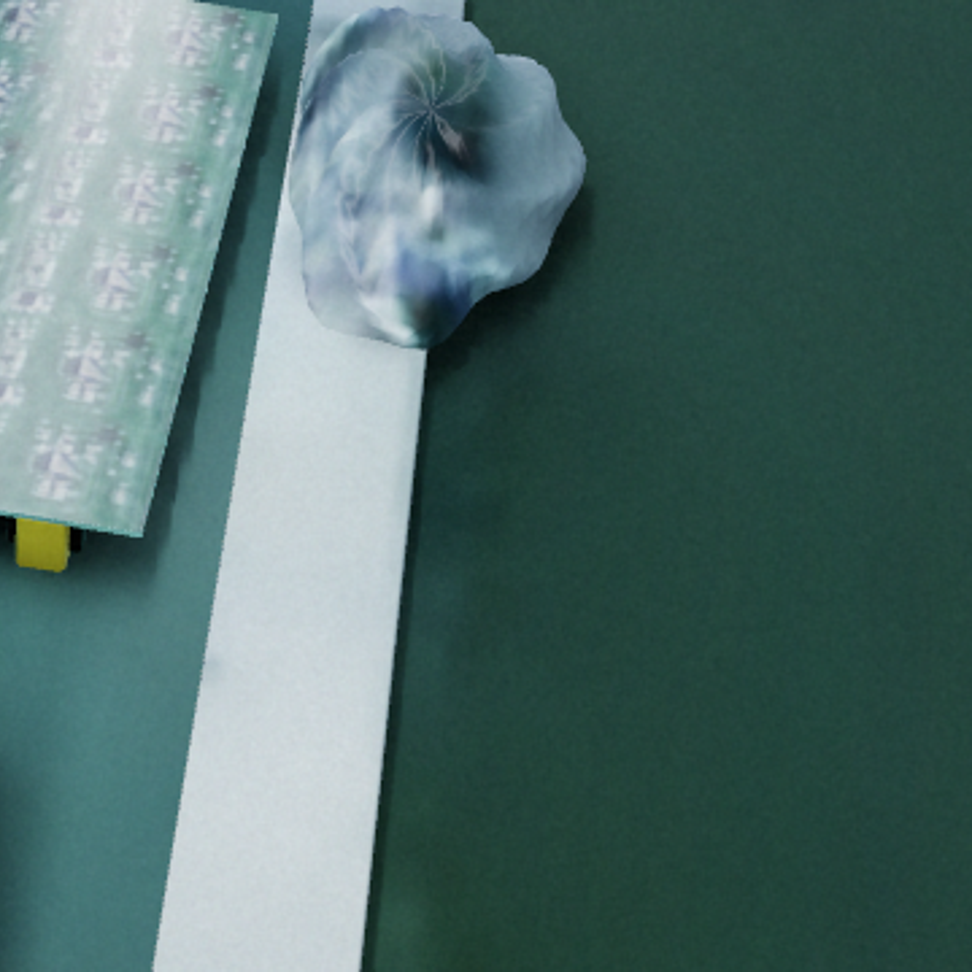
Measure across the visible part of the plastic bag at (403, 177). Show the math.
Real size ≈ 7.5 cm
Edge pixels: (292, 159), (569, 204)
Size in the image = sqrt((569 - 292)^2 + (204 - 159)^2) = 281 px
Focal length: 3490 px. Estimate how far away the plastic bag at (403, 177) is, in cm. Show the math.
Distance from the camera = focal length * real size / size in the image = 3490 * 7.5 / 281 = 93.1 cm
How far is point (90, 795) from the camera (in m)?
0.767
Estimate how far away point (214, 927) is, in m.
0.740
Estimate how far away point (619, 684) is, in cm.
81.7
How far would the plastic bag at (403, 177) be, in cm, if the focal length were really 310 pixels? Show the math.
Distance from the camera = focal length * real size / size in the image = 310 * 7.5 / 281 = 8.3 cm
